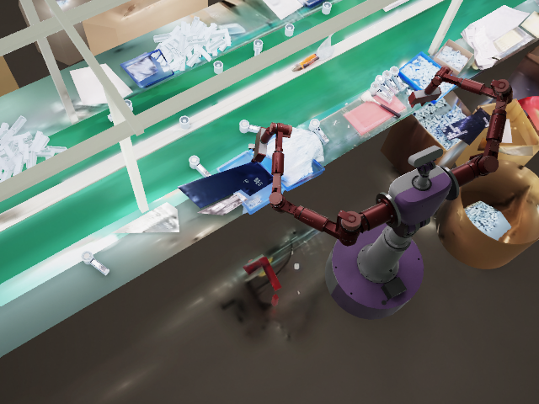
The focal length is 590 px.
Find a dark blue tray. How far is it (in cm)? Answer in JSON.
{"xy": [150, 82], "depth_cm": 338.3}
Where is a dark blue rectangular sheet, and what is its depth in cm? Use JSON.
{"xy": [220, 188], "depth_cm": 310.3}
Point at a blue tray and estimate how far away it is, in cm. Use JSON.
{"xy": [316, 165], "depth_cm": 324.6}
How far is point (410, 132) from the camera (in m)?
3.790
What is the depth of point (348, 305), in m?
3.547
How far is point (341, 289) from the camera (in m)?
3.452
